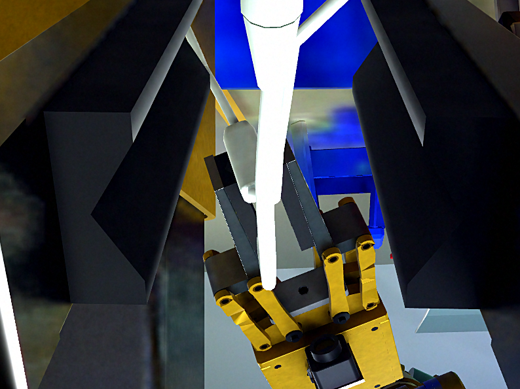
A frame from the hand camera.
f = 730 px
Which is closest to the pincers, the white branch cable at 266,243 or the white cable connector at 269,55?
The white cable connector.

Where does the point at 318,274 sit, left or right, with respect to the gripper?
Hmm, right.

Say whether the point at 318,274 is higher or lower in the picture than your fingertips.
The point at 318,274 is lower in the picture.

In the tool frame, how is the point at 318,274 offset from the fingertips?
Go 2.0 cm right, 19.8 cm down and 23.4 cm forward.

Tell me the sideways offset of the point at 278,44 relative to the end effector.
Just about 1 millimeter to the left.

